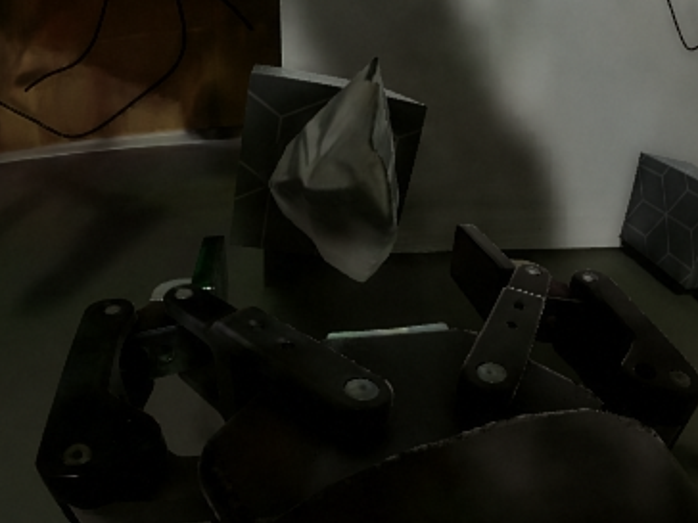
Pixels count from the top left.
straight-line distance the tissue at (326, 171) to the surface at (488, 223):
11.7 inches.
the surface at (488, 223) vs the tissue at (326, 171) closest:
The tissue at (326, 171).
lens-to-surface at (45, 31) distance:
32.9 inches.
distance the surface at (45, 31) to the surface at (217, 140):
21.6 inches.
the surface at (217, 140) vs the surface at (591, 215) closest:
The surface at (591, 215).
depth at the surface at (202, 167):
30.1 inches.
